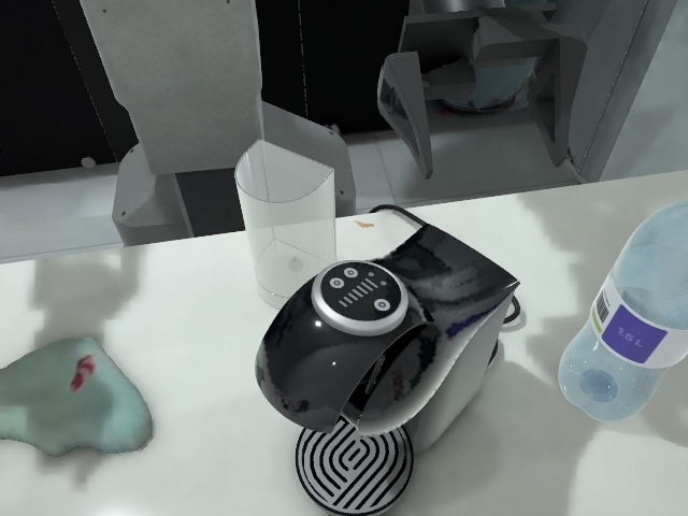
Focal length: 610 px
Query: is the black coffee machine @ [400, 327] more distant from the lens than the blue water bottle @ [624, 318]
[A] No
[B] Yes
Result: A
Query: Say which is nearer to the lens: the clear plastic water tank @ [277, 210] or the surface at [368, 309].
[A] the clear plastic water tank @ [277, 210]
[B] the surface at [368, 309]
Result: B
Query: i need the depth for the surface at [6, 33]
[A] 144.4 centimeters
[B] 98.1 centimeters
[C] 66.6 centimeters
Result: A
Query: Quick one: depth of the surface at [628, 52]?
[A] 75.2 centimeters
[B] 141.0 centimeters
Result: B
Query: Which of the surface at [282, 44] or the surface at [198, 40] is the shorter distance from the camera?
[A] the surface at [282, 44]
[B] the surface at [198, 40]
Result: B
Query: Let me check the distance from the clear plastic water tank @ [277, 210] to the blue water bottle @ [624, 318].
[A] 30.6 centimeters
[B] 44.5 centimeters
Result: A
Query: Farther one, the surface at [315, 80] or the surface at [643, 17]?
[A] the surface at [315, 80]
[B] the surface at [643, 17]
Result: A
